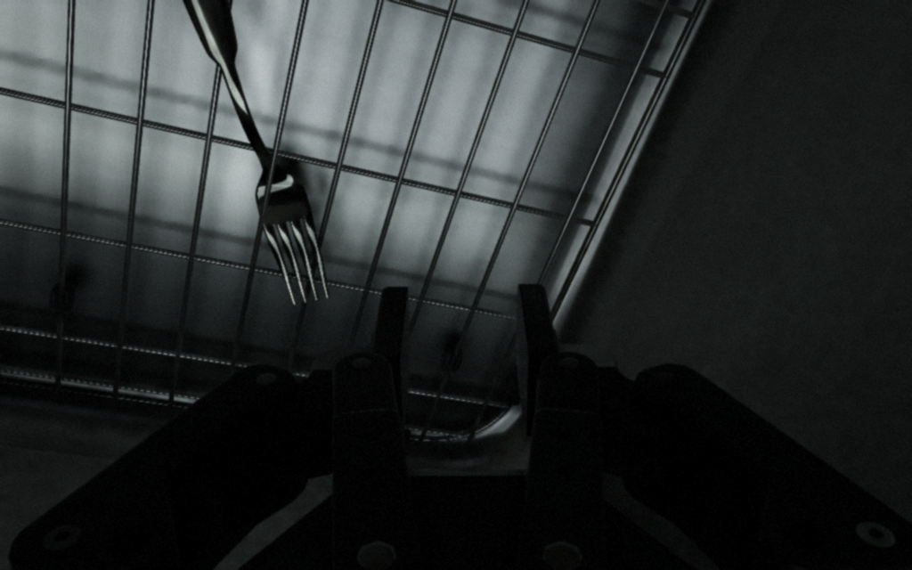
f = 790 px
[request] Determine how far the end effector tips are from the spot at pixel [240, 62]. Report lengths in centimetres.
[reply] I'd put it at 18.5 cm.
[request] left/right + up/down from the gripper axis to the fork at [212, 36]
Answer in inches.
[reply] Move the gripper 3.6 in left and 2.1 in up.
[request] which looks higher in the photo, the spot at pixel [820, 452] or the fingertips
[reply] The fingertips are higher in the photo.
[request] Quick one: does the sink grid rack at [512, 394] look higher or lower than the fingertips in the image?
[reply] The sink grid rack at [512, 394] is lower in the image.
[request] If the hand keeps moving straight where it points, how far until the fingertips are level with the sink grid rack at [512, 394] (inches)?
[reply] Approx. 7.0 in.
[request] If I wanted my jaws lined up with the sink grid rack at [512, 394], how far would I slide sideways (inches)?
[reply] I'd say 1.1 in right.
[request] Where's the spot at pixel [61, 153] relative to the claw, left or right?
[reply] Left, as far as I can tell.
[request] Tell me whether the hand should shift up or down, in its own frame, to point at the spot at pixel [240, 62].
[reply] In the end effector's frame, the vertical direction toward the spot at pixel [240, 62] is up.
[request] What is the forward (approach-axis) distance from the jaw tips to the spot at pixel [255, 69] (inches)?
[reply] 6.2 in in the pointing direction.
